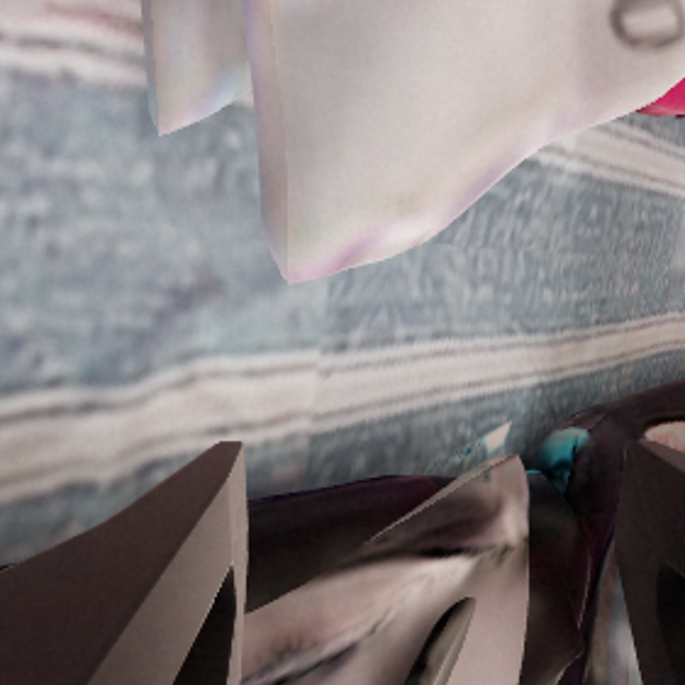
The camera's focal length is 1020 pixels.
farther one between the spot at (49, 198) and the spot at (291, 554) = The spot at (291, 554)
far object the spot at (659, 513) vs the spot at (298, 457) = The spot at (298, 457)
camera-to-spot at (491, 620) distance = 29.9 centimeters
